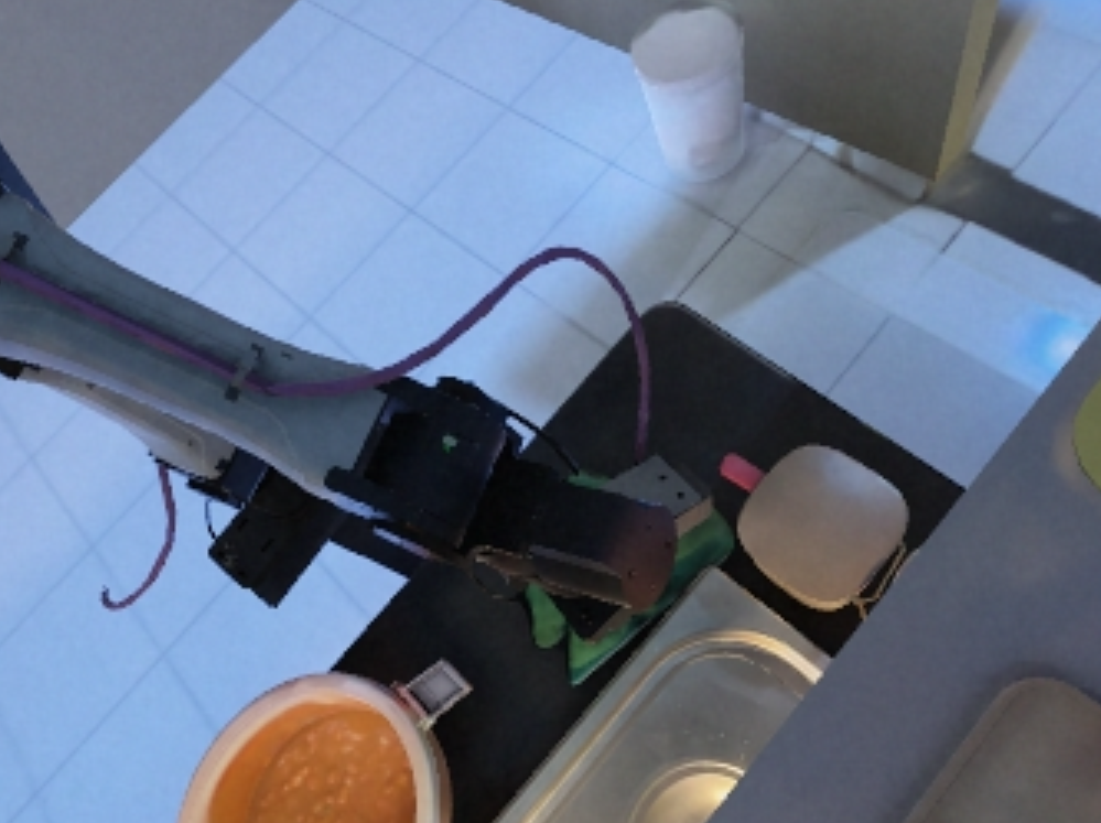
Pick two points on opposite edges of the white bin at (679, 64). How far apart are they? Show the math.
True size ≈ 21.6 cm
Edge pixels: (645, 89), (743, 89)
Size in pixels = 743 - 645 = 98 px
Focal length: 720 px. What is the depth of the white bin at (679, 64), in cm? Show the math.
Distance from the camera = focal length * true size / size in pixels = 720 * 21.6 / 98 = 158.7 cm
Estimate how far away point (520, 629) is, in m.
0.63
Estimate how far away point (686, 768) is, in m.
0.55
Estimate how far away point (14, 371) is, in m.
0.37
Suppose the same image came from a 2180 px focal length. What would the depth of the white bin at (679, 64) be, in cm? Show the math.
Distance from the camera = focal length * true size / size in pixels = 2180 * 21.6 / 98 = 480.5 cm
